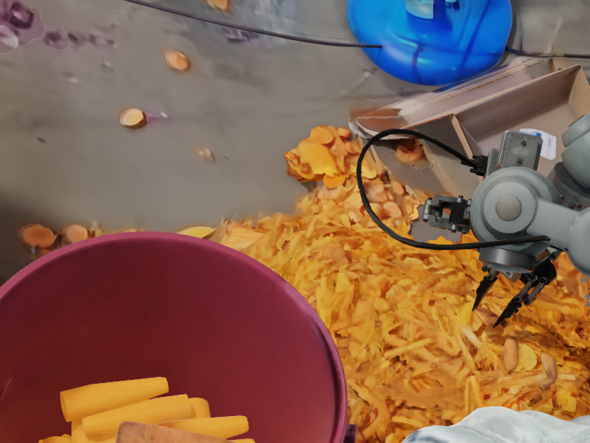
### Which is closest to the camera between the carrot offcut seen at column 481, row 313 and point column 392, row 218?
the carrot offcut seen at column 481, row 313

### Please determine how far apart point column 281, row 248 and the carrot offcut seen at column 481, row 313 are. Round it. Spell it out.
forty-one centimetres

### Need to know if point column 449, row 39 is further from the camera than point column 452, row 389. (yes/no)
yes

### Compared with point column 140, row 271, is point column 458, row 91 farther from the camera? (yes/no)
yes

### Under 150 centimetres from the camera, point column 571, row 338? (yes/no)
no

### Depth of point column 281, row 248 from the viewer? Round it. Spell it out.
two hundred seventy-six centimetres

